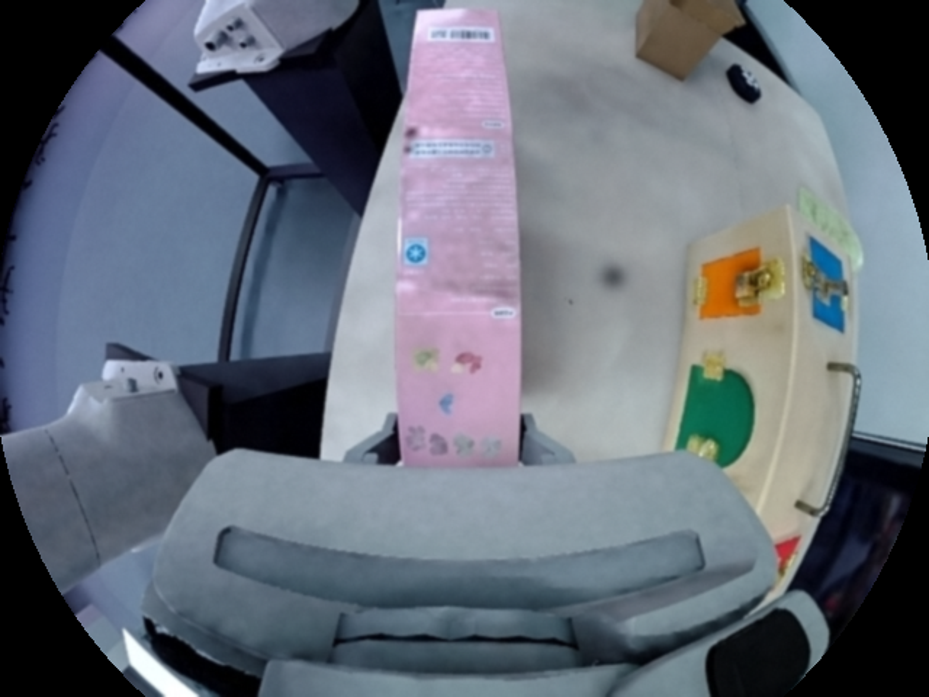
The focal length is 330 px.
how far is the wooden latch toy box at (781, 275) off the gripper centerline, left or right? Roughly is fine.
21 cm to the right
